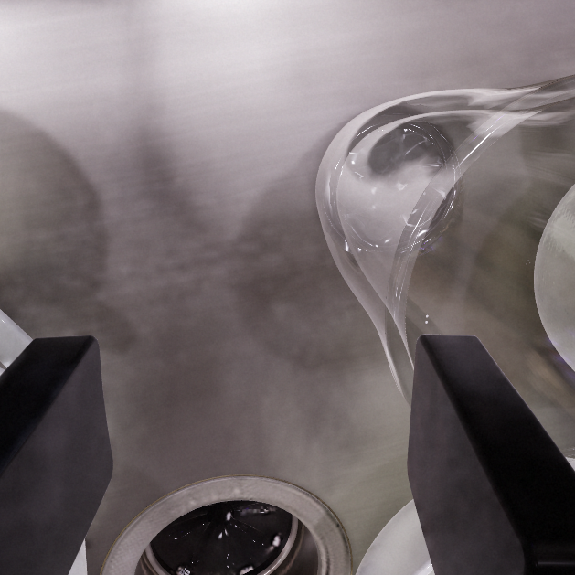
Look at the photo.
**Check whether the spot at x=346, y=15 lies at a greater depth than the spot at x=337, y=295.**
nope

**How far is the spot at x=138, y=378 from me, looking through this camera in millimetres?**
237

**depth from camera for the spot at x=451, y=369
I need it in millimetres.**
63

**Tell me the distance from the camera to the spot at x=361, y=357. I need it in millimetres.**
254

